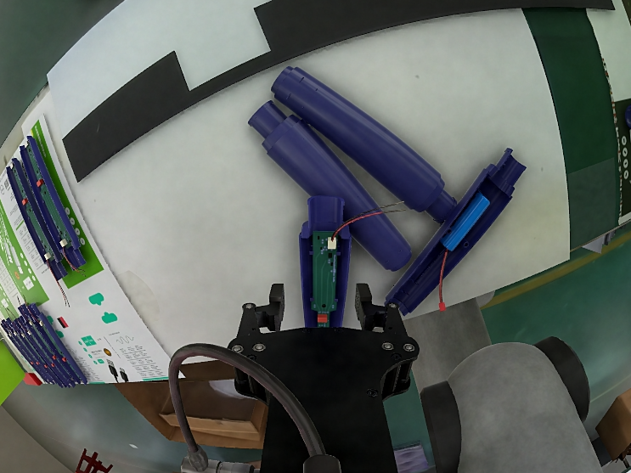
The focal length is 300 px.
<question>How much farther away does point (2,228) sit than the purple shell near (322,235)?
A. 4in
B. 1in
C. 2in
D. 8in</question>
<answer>C</answer>
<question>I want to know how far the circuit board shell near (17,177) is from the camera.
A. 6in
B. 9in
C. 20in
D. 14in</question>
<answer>B</answer>
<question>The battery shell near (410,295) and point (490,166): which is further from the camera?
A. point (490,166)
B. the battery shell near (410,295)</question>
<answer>B</answer>
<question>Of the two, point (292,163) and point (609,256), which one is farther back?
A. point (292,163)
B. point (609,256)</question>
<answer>B</answer>
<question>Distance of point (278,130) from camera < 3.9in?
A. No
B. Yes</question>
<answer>A</answer>
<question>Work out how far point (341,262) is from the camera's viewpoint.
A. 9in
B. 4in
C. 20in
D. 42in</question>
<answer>A</answer>
